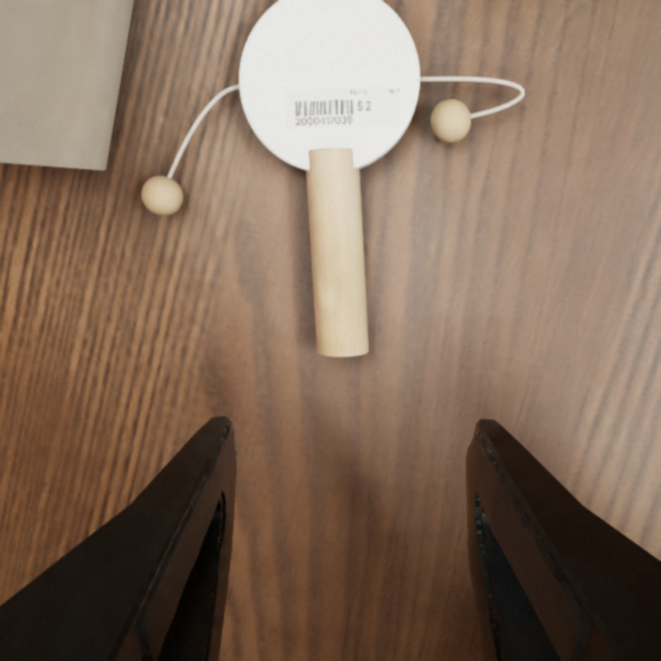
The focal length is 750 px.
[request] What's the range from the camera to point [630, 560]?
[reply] 9.0 centimeters
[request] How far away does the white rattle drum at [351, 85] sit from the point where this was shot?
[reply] 20.5 centimeters
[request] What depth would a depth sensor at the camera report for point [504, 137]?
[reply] 21.9 centimeters
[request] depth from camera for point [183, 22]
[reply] 21.6 centimeters
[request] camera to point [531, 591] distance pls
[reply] 9.9 centimeters
